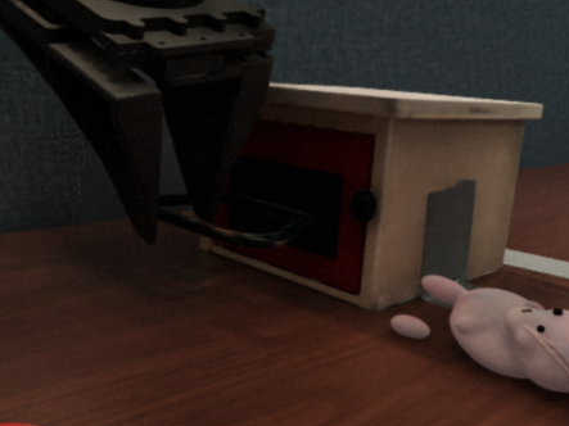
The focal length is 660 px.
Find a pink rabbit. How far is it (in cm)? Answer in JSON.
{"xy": [506, 341], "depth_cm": 26.6}
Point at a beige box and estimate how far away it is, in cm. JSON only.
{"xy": [439, 172], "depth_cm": 34.2}
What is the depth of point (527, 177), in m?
0.879
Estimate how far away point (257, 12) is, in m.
0.290
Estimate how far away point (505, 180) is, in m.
0.398
